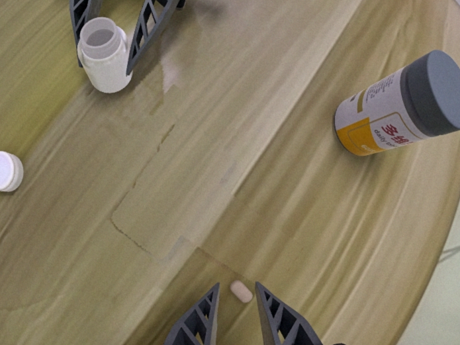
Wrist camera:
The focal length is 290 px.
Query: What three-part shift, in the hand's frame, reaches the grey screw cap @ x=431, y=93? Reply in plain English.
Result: Getting the fingertips onto the grey screw cap @ x=431, y=93 requires moving 10.7 cm to the right, 10.2 cm up and 1.9 cm forward.
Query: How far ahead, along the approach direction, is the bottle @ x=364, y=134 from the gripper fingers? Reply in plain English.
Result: The remaining forward travel before the fingers are even with the bottle @ x=364, y=134 is 7.7 cm.
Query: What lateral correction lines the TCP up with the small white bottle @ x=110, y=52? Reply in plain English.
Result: Compared with the fingertips, the small white bottle @ x=110, y=52 sits off to the side by 7.3 cm to the left.
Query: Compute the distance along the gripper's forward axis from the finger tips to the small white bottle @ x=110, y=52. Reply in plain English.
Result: The forward distance from the fingertips along the gripper's pointing direction to the small white bottle @ x=110, y=52 is 4.8 cm.
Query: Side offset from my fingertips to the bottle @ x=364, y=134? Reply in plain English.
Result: The side offset from the fingertips to the bottle @ x=364, y=134 works out to 9.6 cm to the right.
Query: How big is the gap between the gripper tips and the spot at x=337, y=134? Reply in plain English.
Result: From the end effector fingertips to the spot at x=337, y=134 it is 14.7 cm.
